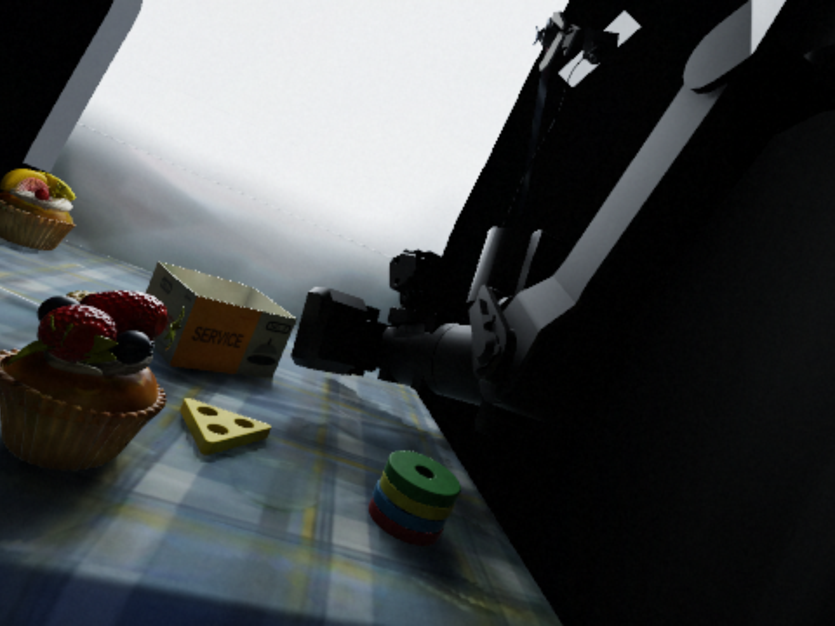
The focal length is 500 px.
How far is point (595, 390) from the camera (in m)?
0.287
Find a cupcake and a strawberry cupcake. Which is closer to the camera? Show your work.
Cupcake: at (40, 197), depth ≈ 48.6 cm
Strawberry cupcake: at (79, 395), depth ≈ 20.0 cm
Depths: 20.0 < 48.6
Closer: strawberry cupcake
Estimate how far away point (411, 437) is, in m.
0.433
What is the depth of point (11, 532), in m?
0.171
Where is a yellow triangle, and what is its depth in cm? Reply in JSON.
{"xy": [214, 421], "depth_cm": 29.1}
